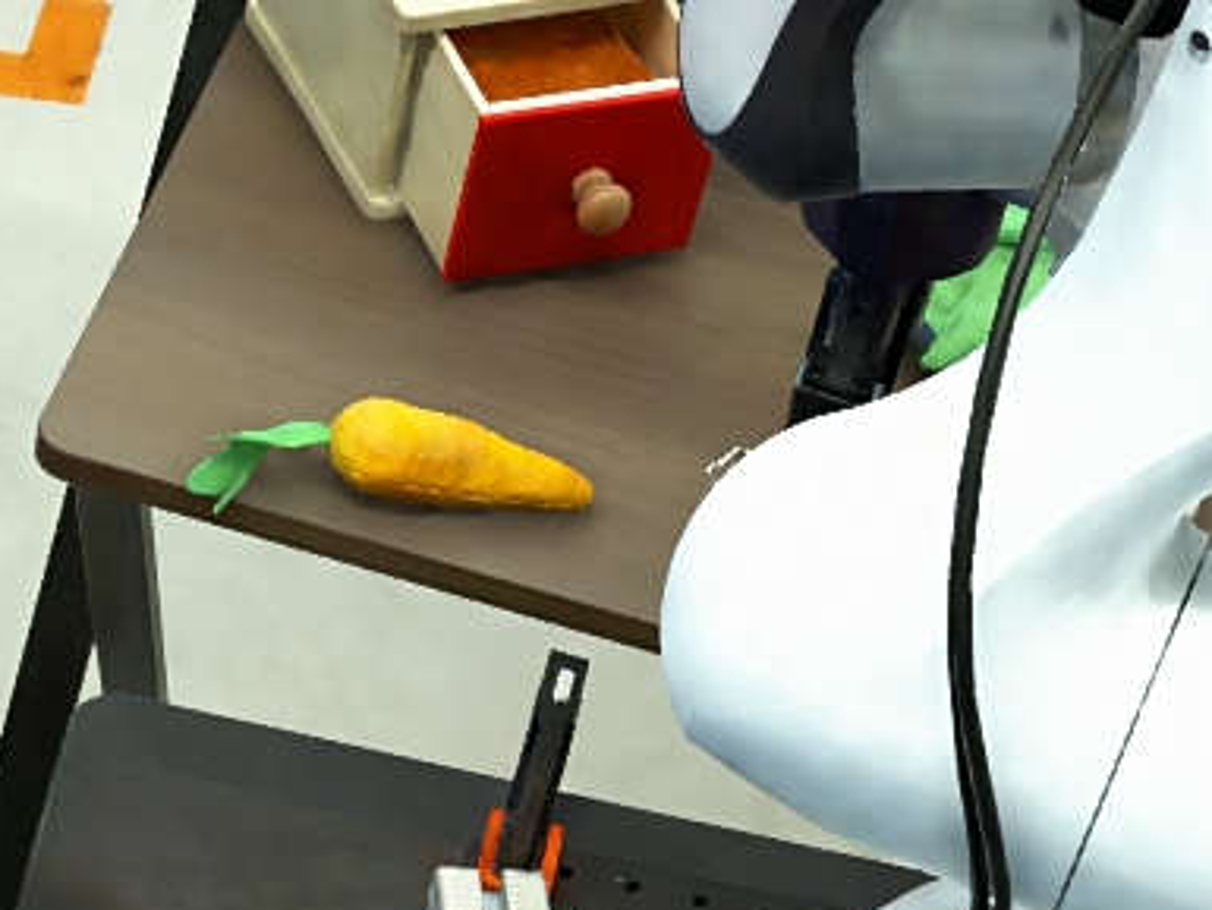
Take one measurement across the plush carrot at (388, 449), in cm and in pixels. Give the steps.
True span ≈ 3.8 cm
Edges: (388, 400), (388, 497)
Span in the image = 497 - 400 = 97 px
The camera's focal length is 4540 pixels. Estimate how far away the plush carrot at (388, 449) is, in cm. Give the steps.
Distance = focal length × true span / span in the image = 4540 × 3.8 / 97 = 177.9 cm
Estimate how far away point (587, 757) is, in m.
2.750
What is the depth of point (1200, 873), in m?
1.147
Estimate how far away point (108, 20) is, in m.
3.169
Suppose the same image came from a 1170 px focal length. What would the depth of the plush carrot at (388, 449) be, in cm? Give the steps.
Distance = focal length × true span / span in the image = 1170 × 3.8 / 97 = 45.8 cm
